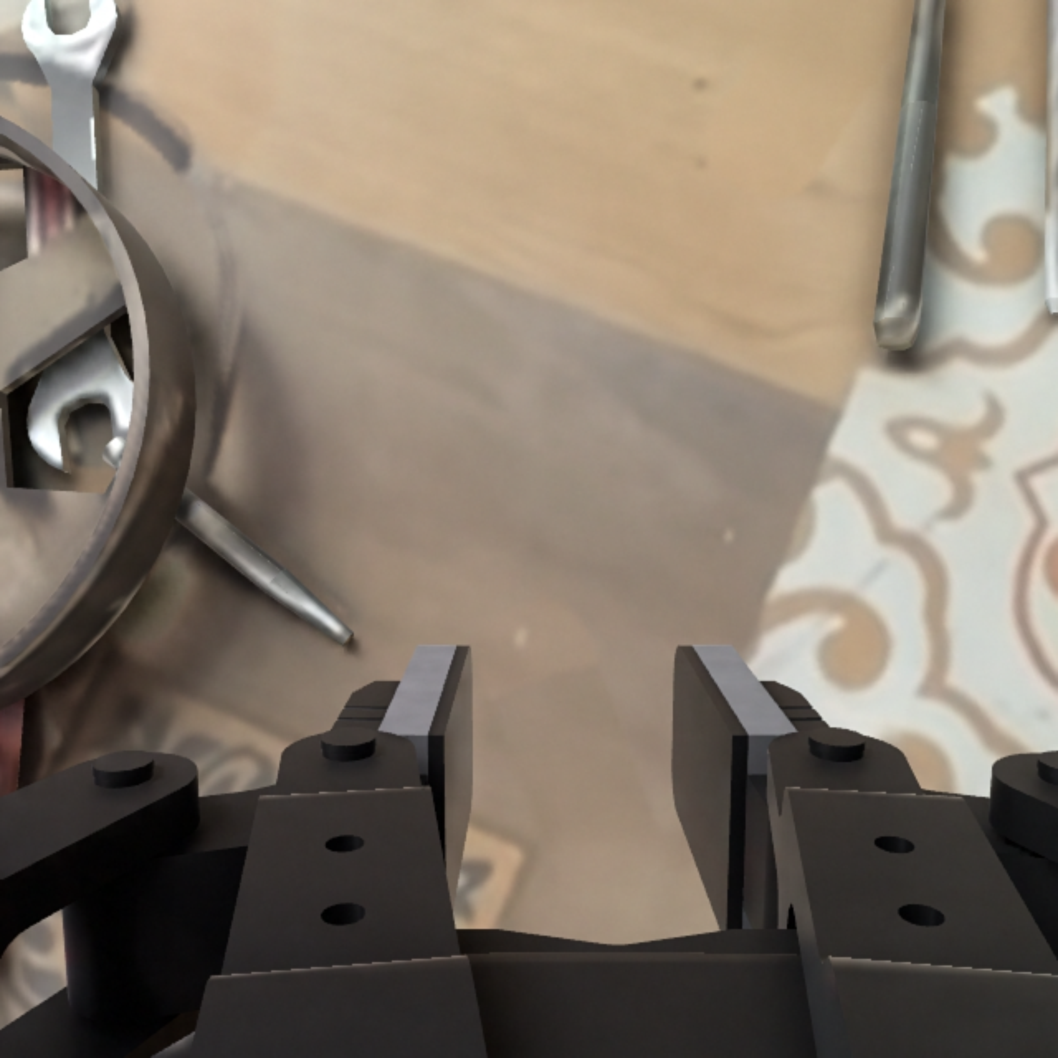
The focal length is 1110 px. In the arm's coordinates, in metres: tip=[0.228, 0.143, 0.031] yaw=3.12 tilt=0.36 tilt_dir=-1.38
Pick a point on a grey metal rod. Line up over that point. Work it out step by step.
Grey metal rod: pixel (929, 23)
Going straight down, the gripper lands at: (593, 738)
Gap right in the image ≈ 0.082 m
Gap up in the image ≈ 0.170 m
Image right, in the arm's axes = (cos(yaw), sin(yaw)) = (cos(3.12), sin(3.12)) = (-1.000, 0.022)
Image up, in the arm's axes = (-sin(yaw), cos(yaw)) = (-0.022, -1.000)
Move = gap right × image right + gap up × image up = 0.082 × (-1.000, 0.022) + 0.170 × (-0.022, -1.000) = (-0.086, -0.168) m
Target = tip + move = (0.228, 0.143) + (-0.086, -0.168) = (0.142, -0.025) m
Length of the move = √((-0.086)² + (-0.168)²) = 0.189 m
Lined up to begin with (within 0.02 m)? 0.189 ≥ 0.02, so no
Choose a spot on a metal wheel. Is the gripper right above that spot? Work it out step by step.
Metal wheel: pixel (58, 559)
Going straight down, the gripper lands at: (593, 738)
Gap right in the image ≈ -0.121 m
Gap up in the image ≈ 0.039 m
Image right, in the arm's axes = (cos(yaw), sin(yaw)) = (cos(3.12), sin(3.12)) = (-1.000, 0.022)
Image up, in the arm's axes = (-sin(yaw), cos(yaw)) = (-0.022, -1.000)
Move = gap right × image right + gap up × image up = -0.121 × (-1.000, 0.022) + 0.039 × (-0.022, -1.000) = (0.120, -0.042) m
Target = tip + move = (0.228, 0.143) + (0.120, -0.042) = (0.348, 0.101) m
Length of the move = √(0.120² + (-0.042)²) = 0.127 m
Lined up (within 0.02 m)? 0.127 ≥ 0.02, so no
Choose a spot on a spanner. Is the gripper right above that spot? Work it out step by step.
Spanner: pixel (76, 111)
Going straight down, the gripper lands at: (593, 738)
Gap right in the image ≈ -0.132 m
Gap up in the image ≈ 0.158 m
Image right, in the arm's axes = (cos(yaw), sin(yaw)) = (cos(3.12), sin(3.12)) = (-1.000, 0.022)
Image up, in the arm's axes = (-sin(yaw), cos(yaw)) = (-0.022, -1.000)
Move = gap right × image right + gap up × image up = -0.132 × (-1.000, 0.022) + 0.158 × (-0.022, -1.000) = (0.129, -0.161) m
Target = tip + move = (0.228, 0.143) + (0.129, -0.161) = (0.357, -0.018) m
Length of the move = √(0.129² + (-0.161)²) = 0.206 m
Lined up (within 0.02 m)? 0.206 ≥ 0.02, so no
